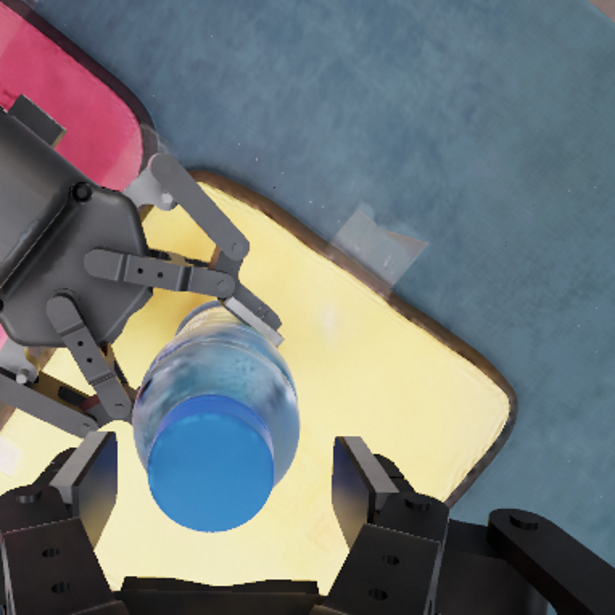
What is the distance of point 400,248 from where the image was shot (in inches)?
14.57

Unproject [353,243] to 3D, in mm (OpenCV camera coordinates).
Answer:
(27, -41, 365)

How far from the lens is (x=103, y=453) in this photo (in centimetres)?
12.8

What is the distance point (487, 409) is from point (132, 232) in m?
0.277

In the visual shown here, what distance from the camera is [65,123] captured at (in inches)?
12.75

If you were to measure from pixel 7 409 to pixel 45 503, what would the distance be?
289mm

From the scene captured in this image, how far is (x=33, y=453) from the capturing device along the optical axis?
1.126 ft

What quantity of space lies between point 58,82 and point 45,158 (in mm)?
153

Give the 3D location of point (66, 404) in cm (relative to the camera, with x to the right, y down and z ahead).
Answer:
(-11.6, 4.7, 23.7)

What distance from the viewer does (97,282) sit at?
0.227m

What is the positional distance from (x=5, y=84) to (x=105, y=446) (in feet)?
0.954

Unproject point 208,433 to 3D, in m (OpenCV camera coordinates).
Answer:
(-0.030, 0.038, 0.154)

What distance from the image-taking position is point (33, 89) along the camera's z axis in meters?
0.319

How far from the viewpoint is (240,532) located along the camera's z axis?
1.222 ft

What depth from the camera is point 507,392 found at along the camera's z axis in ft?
1.275

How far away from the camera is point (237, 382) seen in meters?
0.183
